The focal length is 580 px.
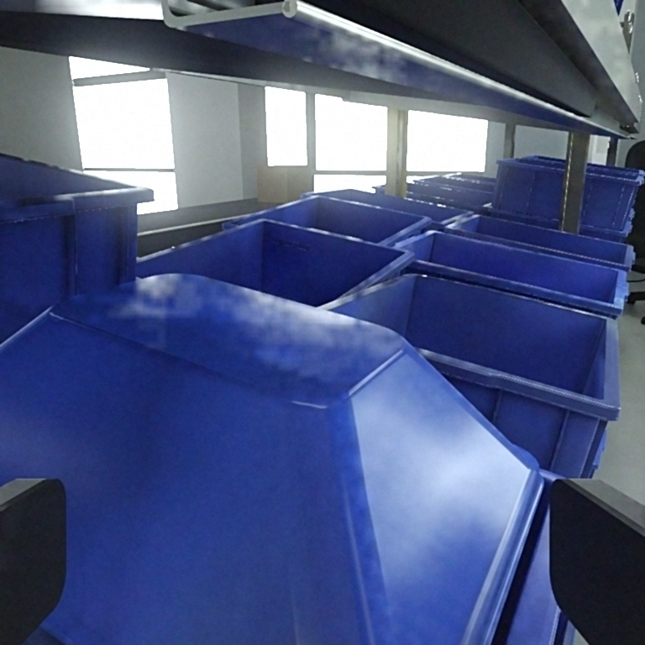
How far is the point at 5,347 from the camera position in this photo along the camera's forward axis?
38.5 cm

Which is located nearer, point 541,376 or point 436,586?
point 436,586

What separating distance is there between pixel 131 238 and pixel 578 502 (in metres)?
0.62

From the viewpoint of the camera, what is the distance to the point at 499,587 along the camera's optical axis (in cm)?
35.6

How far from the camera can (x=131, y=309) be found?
1.320 ft

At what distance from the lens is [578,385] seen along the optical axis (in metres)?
1.00

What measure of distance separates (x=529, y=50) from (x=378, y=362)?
20.8 centimetres

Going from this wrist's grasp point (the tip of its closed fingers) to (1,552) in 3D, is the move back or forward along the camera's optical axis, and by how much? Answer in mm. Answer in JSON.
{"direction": "back", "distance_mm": 26}

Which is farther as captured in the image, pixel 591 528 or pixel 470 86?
pixel 470 86

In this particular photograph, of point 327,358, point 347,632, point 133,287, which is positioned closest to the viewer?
point 347,632

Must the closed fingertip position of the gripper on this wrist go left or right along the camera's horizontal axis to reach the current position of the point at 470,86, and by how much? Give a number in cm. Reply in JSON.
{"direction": "right", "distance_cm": 6.9}

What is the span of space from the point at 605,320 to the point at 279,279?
674mm

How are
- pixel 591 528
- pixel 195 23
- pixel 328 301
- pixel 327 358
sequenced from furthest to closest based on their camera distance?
pixel 328 301 > pixel 327 358 > pixel 195 23 > pixel 591 528

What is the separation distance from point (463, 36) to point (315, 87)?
1728 millimetres

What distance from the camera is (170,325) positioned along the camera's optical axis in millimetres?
382

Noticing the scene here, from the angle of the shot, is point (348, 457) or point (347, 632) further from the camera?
point (348, 457)

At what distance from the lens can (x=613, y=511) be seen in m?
0.08

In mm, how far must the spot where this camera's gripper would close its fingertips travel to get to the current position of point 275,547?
179

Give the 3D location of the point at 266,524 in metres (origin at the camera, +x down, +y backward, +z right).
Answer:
(0.097, -0.279, -0.027)

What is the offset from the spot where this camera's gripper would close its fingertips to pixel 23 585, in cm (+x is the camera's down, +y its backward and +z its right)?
(0.3, 2.0, -4.3)

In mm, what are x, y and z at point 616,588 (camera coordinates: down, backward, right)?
(36, -79, 40)

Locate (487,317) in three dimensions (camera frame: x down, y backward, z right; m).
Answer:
(-0.010, -1.050, 0.299)

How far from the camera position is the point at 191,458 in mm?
306

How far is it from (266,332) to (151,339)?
7.5cm

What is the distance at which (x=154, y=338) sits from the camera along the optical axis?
358 millimetres

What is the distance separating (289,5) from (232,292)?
1.155ft

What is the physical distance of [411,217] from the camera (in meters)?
1.60
